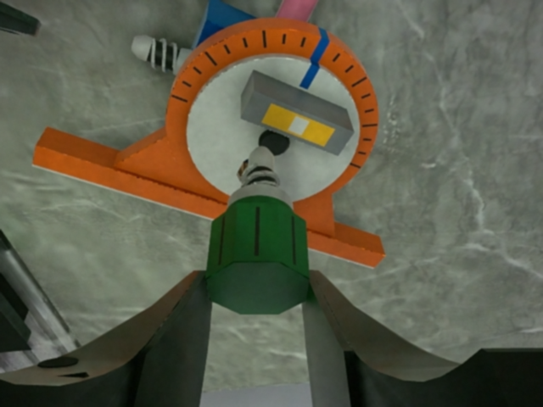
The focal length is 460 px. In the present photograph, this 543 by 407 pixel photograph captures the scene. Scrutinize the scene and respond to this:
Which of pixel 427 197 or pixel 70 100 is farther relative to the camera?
pixel 427 197

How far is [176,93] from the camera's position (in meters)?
0.193

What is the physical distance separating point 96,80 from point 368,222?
0.626 ft

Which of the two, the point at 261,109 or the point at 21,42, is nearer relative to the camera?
the point at 261,109

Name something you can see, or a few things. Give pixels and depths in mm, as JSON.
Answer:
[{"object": "green fastener", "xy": [260, 218], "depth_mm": 135}, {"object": "bolt", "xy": [175, 57], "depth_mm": 211}, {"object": "plate", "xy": [317, 153], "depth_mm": 210}]

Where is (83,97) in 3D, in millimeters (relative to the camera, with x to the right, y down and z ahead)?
(-100, -56, 243)

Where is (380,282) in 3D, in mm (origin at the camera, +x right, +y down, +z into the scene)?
(85, 62, 359)

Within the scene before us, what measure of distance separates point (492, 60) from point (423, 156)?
0.065m

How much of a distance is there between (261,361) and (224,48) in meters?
0.325

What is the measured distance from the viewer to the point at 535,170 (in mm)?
290

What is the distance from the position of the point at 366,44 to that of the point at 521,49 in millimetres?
81

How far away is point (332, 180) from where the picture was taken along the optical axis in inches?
8.71

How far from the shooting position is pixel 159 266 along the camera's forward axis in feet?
1.096

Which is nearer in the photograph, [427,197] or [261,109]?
[261,109]

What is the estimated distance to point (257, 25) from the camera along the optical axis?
17.9 centimetres

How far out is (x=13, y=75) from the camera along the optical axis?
0.233m

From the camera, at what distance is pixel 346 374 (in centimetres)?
8.1

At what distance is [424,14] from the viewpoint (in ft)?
0.728
